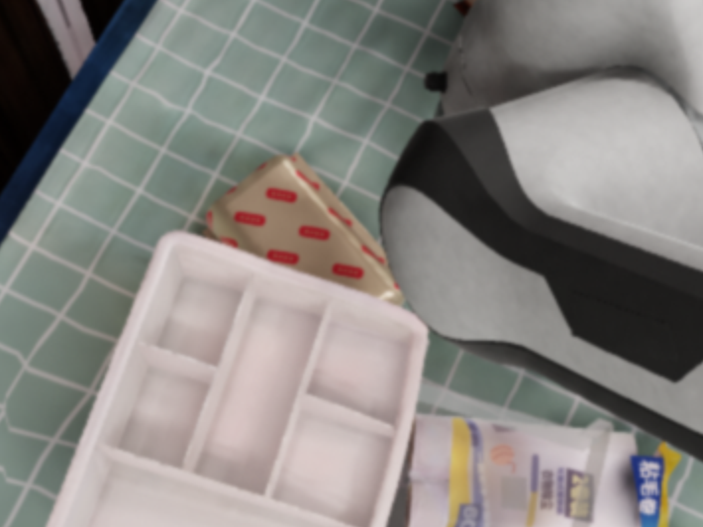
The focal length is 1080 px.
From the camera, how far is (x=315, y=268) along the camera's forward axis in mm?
795

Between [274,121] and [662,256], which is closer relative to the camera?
[662,256]

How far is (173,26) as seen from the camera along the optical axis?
2.971 feet

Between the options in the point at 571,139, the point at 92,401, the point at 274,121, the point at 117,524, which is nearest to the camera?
the point at 571,139

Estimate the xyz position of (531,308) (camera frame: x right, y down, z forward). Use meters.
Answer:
(0.061, 0.015, 0.364)

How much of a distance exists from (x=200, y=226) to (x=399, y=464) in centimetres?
33.6

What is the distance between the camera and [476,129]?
0.401 m

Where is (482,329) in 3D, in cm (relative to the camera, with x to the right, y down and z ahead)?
(4.8, 2.5, 39.7)

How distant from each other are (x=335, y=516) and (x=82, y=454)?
144 millimetres

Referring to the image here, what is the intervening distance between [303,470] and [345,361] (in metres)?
0.067

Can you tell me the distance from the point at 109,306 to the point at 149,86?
18.8 centimetres

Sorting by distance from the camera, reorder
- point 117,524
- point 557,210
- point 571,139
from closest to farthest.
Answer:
point 557,210
point 571,139
point 117,524

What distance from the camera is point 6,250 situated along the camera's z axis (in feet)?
2.731

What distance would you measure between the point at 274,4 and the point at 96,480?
1.583 feet

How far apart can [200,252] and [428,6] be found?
422mm

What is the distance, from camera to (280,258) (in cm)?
79.7

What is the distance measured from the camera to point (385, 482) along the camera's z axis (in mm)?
578

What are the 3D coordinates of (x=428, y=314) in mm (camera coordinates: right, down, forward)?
(30, 20, 421)

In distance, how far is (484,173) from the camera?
384mm

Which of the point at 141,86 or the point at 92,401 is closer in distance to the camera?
the point at 92,401

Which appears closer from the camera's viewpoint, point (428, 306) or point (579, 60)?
point (428, 306)

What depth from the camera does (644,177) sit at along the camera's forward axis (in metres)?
0.398

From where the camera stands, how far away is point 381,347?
63.1cm
